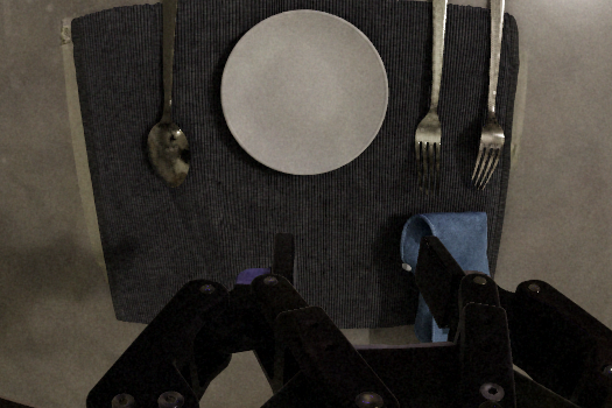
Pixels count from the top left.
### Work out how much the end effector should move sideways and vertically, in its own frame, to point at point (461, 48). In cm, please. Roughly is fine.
12 cm to the right, 9 cm up

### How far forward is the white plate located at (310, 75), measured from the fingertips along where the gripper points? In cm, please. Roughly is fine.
roughly 20 cm

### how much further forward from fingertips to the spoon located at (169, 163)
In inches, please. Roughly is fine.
roughly 7 in

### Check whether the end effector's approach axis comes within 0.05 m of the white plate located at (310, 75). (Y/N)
N

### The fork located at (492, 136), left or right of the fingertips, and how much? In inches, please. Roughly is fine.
6 in to the right

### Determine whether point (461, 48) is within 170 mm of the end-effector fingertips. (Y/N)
N

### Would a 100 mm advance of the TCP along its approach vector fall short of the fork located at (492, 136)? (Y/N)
Y

